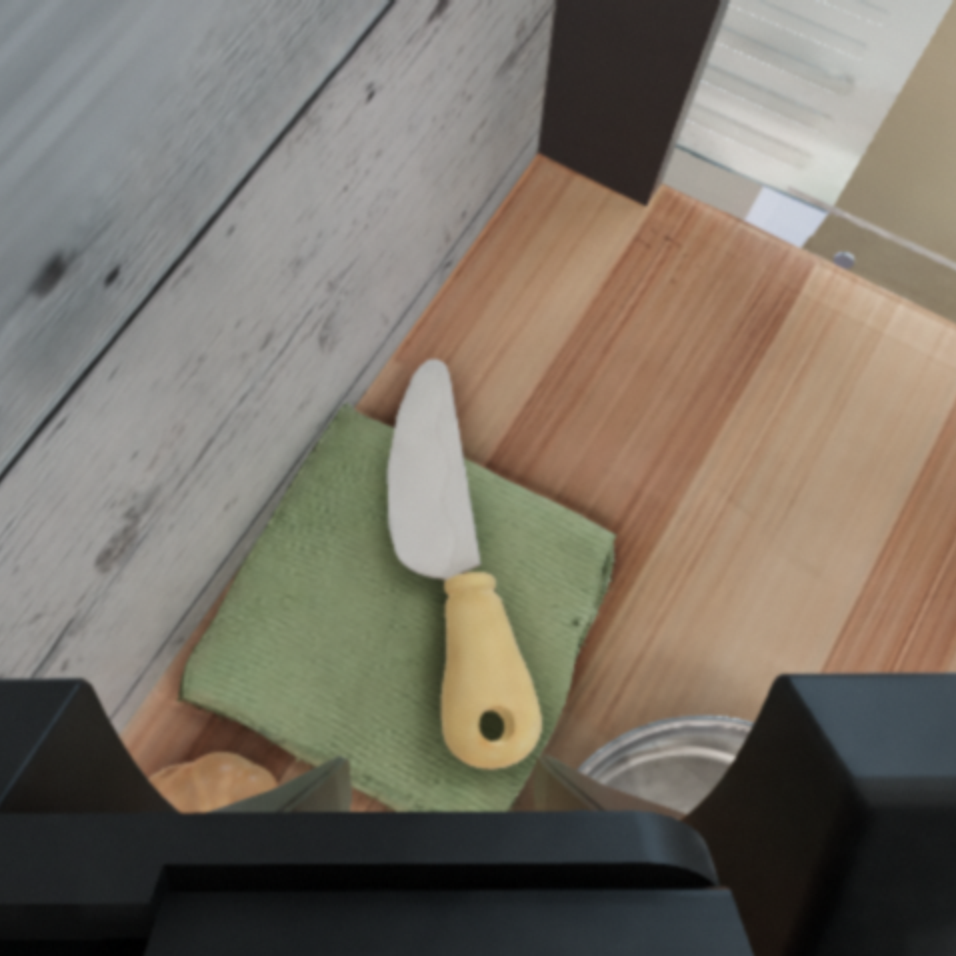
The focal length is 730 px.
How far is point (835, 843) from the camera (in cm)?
4.5
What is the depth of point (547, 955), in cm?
3.5
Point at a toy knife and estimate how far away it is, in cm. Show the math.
Location: (429, 477)
Opposite edges: (405, 394), (503, 767)
Apparent span = √((503 - 405)² + (767 - 394)²) = 386 px
True span ≈ 11.7 cm
Depth = focal length · true span / apparent span = 730 · 11.7 / 386 = 22.1 cm
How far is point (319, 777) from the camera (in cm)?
12.7
